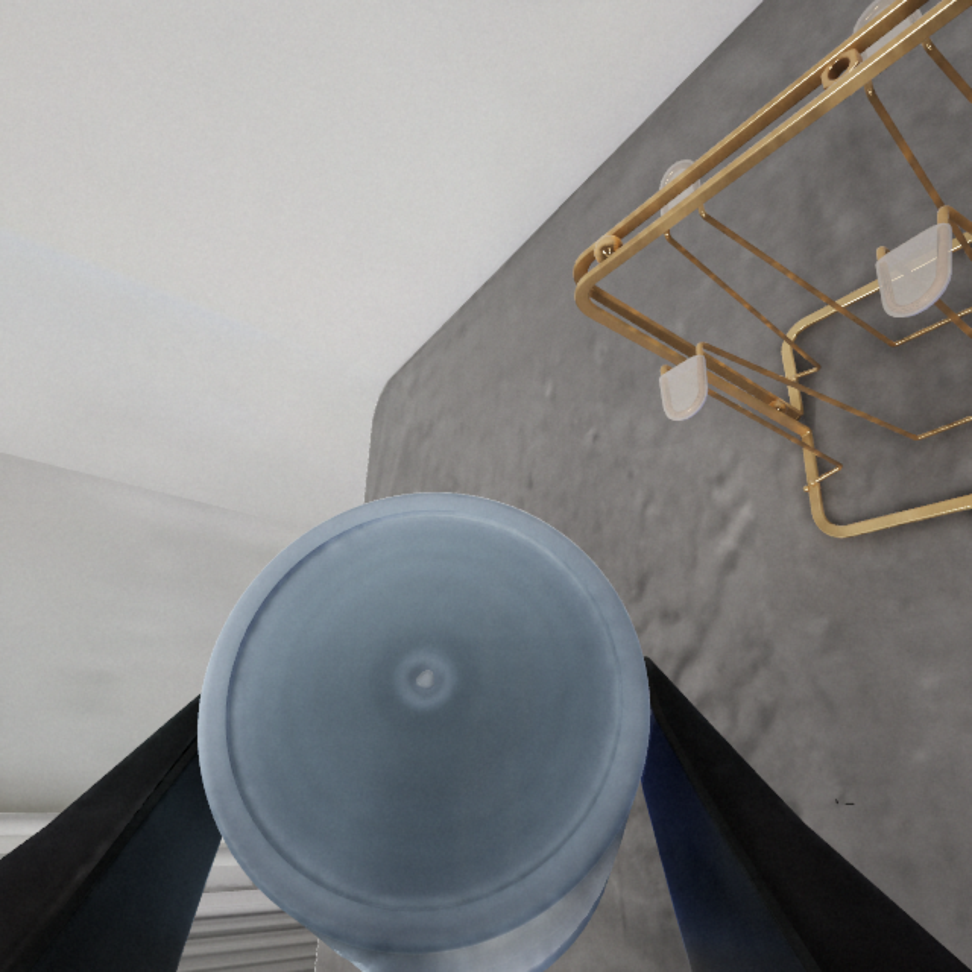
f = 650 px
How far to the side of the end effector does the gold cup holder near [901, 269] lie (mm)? 124 mm to the right
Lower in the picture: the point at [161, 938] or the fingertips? The point at [161, 938]
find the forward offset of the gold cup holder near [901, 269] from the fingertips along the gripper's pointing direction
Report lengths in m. About 0.106 m
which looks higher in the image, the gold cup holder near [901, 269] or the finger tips The gold cup holder near [901, 269]
